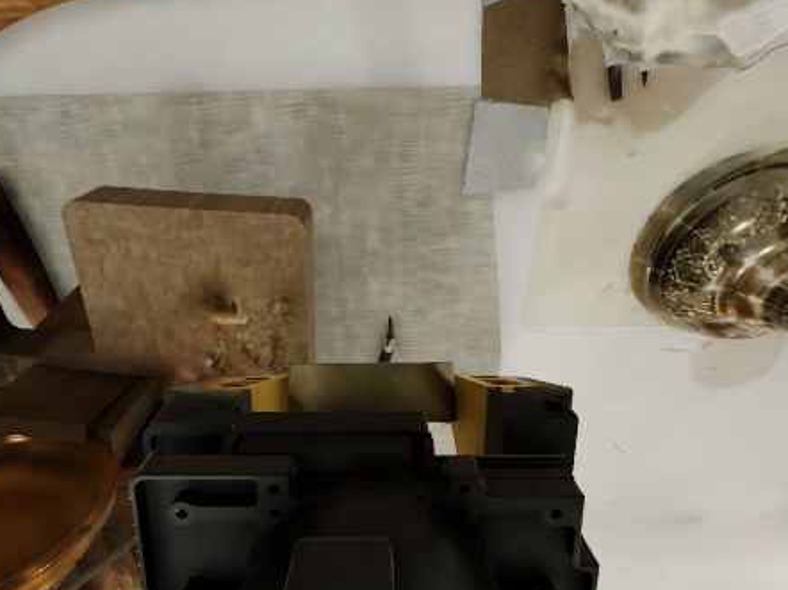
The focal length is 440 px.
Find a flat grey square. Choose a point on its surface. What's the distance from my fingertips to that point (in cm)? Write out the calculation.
Where the fingertips would meet: at (371, 389), depth ≈ 19.5 cm
Flat grey square: at (507, 164), depth ≈ 48.6 cm
Ahead = object depth - fingertip depth = 48.6 - 19.5 = 29.1 cm
Right of the fingertips ≈ 14.8 cm
Down from the fingertips ≈ -16.8 cm
Straight-line distance = sqrt(ahead^2 + right^2 + down^2) = sqrt(29.1^2 + 14.8^2 + (-16.8)^2) = 36.7 cm
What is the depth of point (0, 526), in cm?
21.7
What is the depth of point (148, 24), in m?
0.416
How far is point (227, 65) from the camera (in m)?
0.435
